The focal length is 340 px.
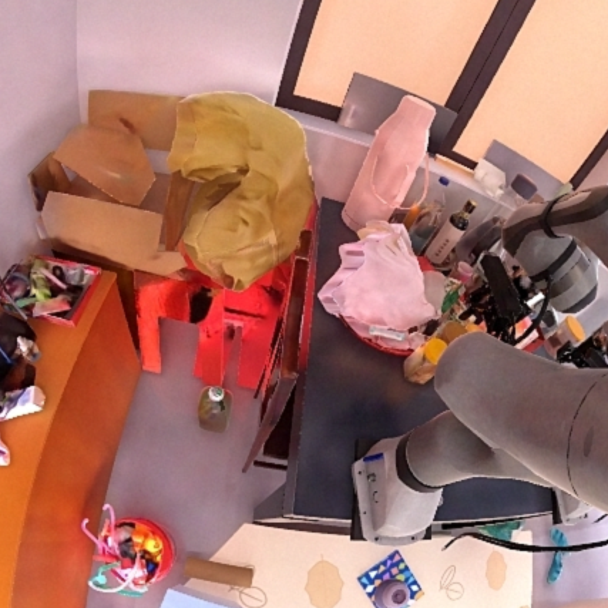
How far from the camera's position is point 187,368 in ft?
4.687

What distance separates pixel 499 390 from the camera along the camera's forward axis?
297 mm

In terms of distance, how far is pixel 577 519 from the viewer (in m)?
0.610

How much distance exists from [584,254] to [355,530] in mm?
602

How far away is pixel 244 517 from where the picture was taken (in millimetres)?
1110

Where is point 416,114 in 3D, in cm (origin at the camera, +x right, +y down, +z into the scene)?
(28.2, -48.5, 75.6)

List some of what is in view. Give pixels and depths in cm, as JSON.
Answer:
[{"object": "red plastic stool", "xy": [202, 306], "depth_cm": 103.9}, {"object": "pink pitcher", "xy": [410, 130], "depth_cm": 78.5}, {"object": "mustard yellow crumpled fabric", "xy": [242, 154], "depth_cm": 72.8}, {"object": "blue patterned square", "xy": [386, 581], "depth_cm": 100.2}, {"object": "pale pink plastic bag", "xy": [370, 285], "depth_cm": 76.1}, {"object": "dark wooden chair", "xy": [288, 360], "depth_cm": 54.2}]

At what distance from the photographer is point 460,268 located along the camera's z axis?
910 millimetres

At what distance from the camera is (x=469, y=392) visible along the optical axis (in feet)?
1.082

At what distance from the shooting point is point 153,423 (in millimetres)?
1238

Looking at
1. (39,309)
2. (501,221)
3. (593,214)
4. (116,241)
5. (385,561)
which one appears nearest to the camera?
(593,214)

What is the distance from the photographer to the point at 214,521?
1.071m

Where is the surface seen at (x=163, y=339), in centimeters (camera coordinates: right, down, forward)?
(-64.4, 15.4, 147.8)

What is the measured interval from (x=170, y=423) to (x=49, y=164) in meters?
1.055

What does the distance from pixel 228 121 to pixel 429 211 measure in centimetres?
60.1

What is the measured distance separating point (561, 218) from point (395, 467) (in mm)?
449

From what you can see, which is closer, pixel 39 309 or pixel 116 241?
pixel 39 309

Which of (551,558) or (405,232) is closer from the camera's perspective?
(405,232)
